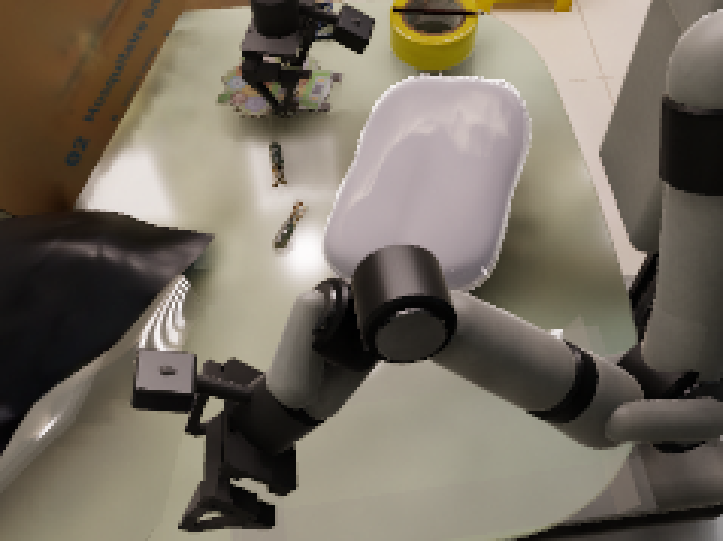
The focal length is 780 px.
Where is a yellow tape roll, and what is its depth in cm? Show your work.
Pixel: (440, 46)
Edge pixels: (390, 27), (477, 27)
Size in pixels = 477 − 390 = 87 px
Real size ≈ 11.4 cm
Depth = focal length × real size ÷ size in pixels = 780 × 11.4 ÷ 87 = 102.2 cm
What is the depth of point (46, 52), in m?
0.95
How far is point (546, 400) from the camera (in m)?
0.57
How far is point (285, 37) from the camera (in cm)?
87.5
